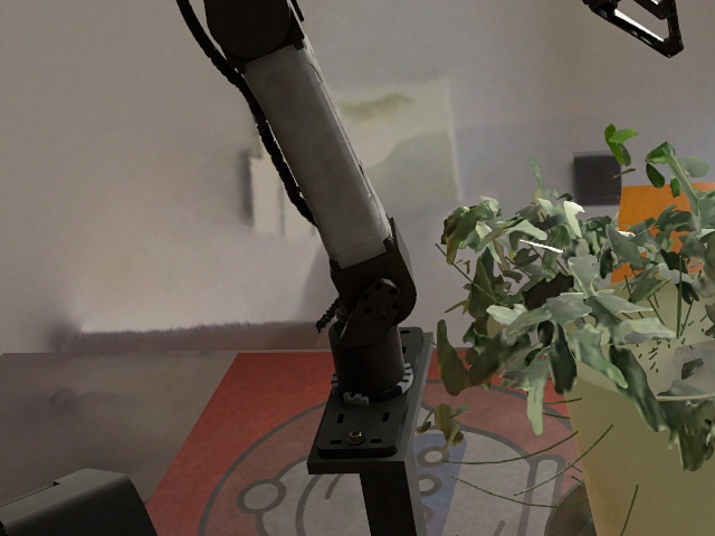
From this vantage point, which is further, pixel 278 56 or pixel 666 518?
pixel 278 56

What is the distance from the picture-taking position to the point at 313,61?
0.955m

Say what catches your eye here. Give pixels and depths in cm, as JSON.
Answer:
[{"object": "trailing green plant", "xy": [669, 453], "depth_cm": 73.2}]

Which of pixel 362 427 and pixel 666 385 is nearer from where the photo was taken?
pixel 666 385

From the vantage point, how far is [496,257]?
834 millimetres

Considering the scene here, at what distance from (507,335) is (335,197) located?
11.62 inches

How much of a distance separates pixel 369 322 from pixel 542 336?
0.276 metres

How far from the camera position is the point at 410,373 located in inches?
43.06

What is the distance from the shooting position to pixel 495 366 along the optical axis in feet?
2.512

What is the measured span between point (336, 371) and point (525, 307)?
320mm

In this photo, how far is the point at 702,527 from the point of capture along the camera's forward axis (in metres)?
0.761

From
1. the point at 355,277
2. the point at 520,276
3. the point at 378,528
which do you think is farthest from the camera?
the point at 378,528

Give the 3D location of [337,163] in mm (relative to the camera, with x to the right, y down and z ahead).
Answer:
(-16, -85, 986)

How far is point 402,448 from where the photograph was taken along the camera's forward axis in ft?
3.360

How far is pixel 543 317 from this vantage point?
0.726m

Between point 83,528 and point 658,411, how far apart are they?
49.5 centimetres

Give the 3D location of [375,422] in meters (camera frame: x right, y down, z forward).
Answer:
(0.016, 0.133, 1.047)

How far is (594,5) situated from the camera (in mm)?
888
